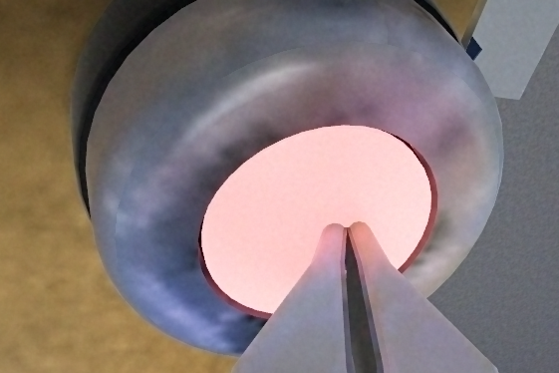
The horizontal offset in the image from the tool tip to pixel 26,26 is 0.052 m to the left.
In the wrist view, the vertical jog that puts the tool tip in line with pixel 26,26 is 0.037 m up.
Looking down the gripper's axis, the fingertips are behind pixel 26,26 by 0.015 m.
